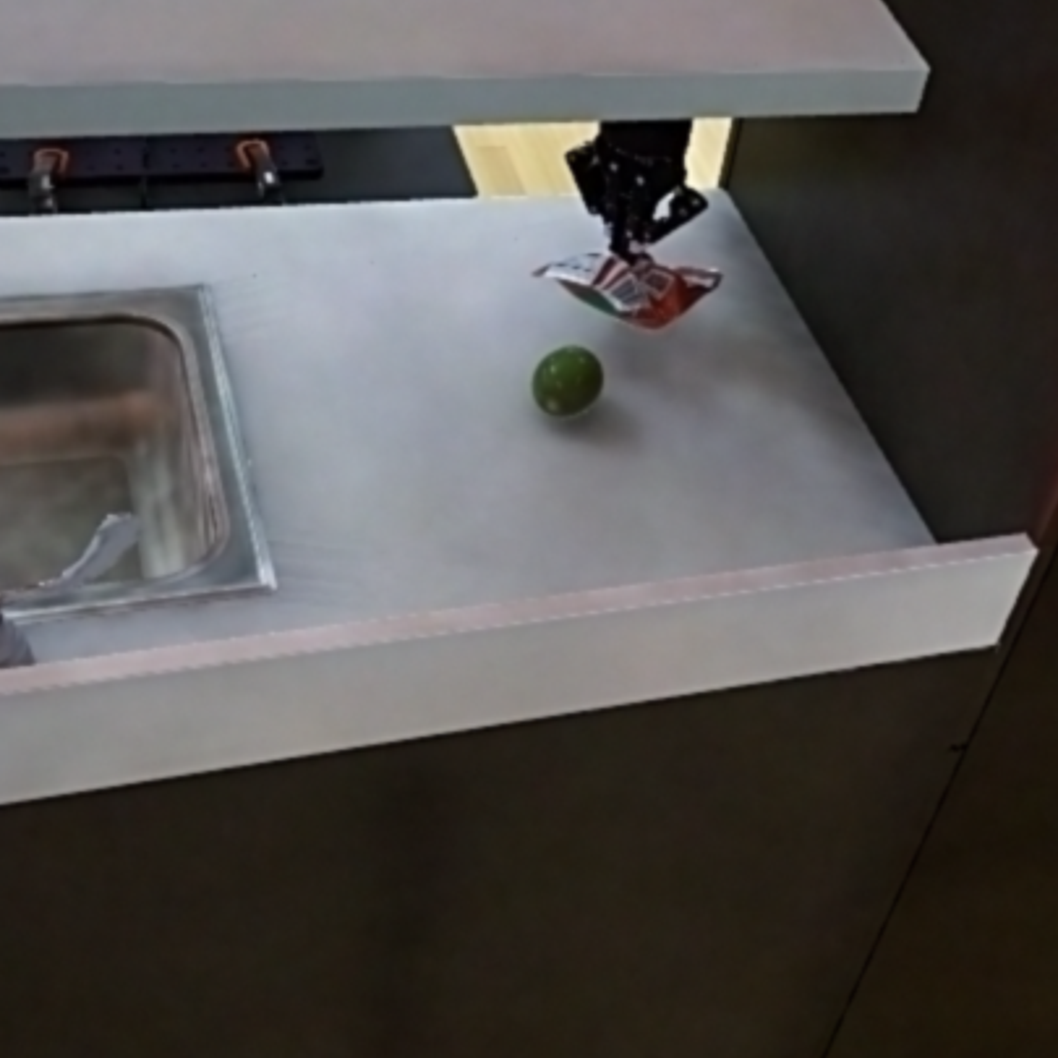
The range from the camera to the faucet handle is 1055 mm.
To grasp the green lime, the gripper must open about 59 mm.
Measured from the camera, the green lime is 1324 mm away.
